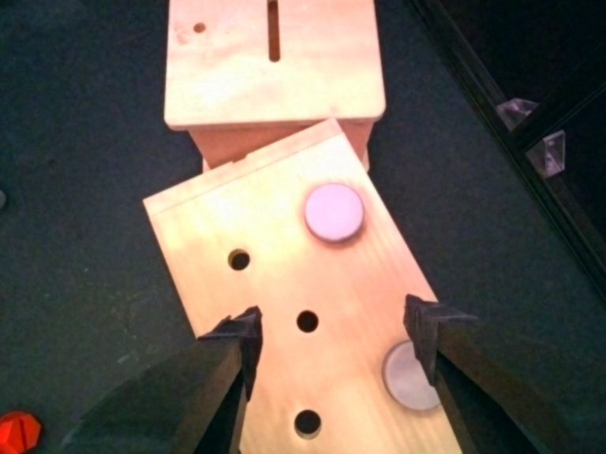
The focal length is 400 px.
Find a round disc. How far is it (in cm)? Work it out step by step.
Location: (342, 206)
Edges: (334, 182), (334, 244)
Size in pixels = 244 - 182 = 62 px
True size: about 3.4 cm
Depth = focal length * true size / size in pixels = 400 * 3.4 / 62 = 21.9 cm
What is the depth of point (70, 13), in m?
0.42
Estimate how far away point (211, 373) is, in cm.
9.0
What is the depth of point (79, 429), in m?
0.07
